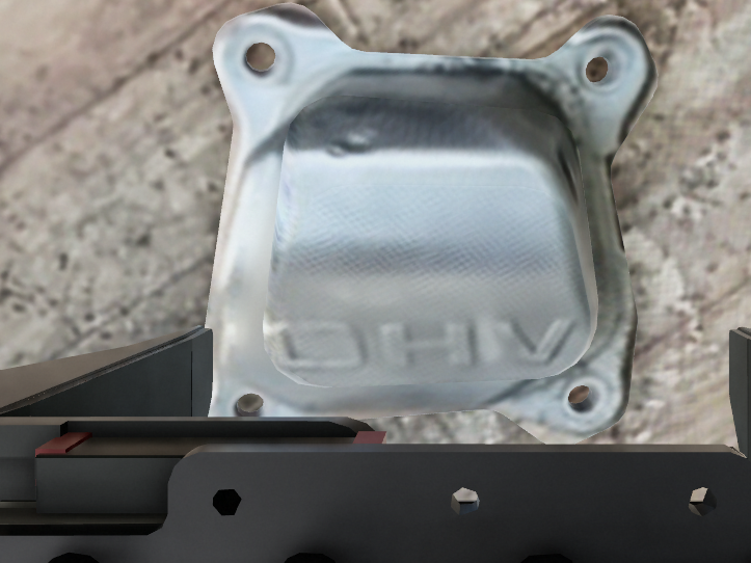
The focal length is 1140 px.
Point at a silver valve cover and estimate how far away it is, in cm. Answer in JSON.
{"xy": [365, 223], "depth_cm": 23.4}
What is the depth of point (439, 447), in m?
0.10
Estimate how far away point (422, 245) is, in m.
0.24
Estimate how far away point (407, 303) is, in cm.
24.1
